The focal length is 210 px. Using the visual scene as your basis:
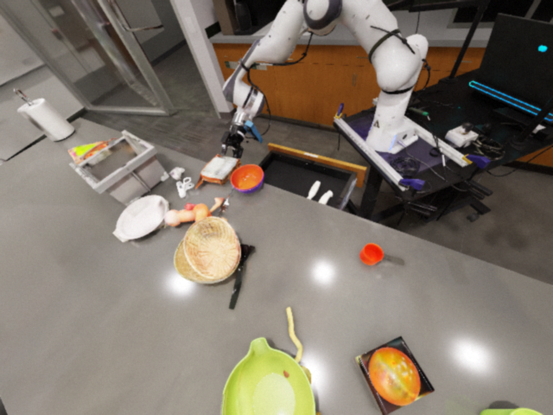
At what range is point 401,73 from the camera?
66.6 centimetres

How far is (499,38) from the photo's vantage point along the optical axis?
897 millimetres

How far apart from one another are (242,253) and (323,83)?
6.503 ft

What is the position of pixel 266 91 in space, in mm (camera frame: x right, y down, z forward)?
(-115, -1340, 2473)

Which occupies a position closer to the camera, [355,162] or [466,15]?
[466,15]

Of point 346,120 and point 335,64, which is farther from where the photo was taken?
point 335,64

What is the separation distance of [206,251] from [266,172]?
53.7 cm

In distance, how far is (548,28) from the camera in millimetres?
754

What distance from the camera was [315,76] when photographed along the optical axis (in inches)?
80.58

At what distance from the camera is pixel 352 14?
2.249ft

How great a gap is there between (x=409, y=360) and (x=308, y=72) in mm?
2279

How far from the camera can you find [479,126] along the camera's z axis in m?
0.963

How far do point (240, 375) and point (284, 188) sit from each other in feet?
2.385

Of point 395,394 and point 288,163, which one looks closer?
point 395,394

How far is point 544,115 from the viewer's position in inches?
30.99

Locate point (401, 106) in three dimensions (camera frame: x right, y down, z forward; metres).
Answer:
(0.473, -0.382, 0.813)

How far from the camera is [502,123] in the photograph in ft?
3.108
